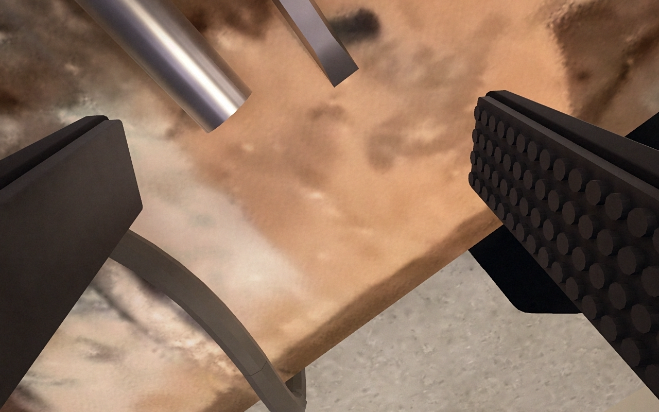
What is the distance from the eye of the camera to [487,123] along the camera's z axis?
0.291ft

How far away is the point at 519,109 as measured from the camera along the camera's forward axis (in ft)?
0.267

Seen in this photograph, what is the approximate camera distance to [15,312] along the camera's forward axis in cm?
5.6

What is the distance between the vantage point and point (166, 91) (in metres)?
0.130

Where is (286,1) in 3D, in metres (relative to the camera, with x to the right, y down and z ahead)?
(-0.012, -0.059, 0.132)

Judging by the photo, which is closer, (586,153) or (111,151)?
(586,153)

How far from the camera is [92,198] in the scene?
0.077 metres

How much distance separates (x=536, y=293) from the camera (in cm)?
87.8

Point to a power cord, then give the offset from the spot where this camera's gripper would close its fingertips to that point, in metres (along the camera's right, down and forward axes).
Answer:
(271, 394), offset (-0.015, 0.084, 0.058)

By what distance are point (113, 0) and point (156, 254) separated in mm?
72

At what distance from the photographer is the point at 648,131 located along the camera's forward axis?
30.33 inches

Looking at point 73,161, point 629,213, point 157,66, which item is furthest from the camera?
point 157,66

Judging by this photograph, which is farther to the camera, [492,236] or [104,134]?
[492,236]

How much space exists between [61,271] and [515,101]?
81mm

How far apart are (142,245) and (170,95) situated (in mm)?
47

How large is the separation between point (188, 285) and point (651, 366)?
125mm

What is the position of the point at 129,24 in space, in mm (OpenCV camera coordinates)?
(-52, -47, 118)

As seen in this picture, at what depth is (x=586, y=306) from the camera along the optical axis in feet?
0.196
